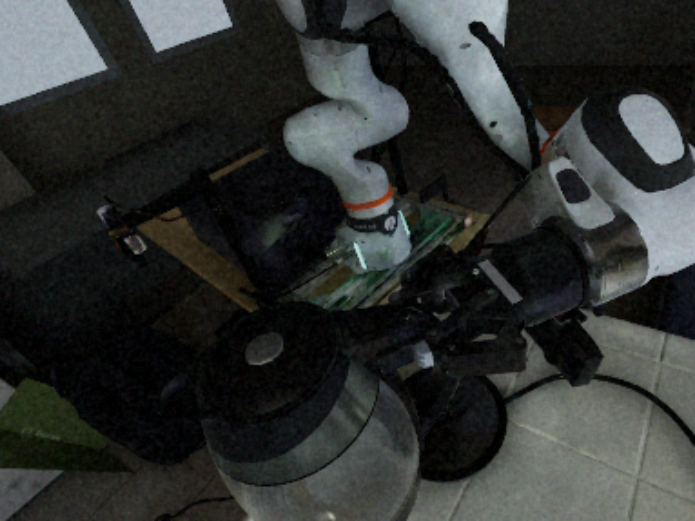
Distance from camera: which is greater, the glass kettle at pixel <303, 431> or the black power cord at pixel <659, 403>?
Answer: The black power cord.
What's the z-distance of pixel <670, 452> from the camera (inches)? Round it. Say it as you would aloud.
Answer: Fifteen inches.
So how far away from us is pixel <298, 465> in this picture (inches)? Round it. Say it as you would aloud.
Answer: Eleven inches.
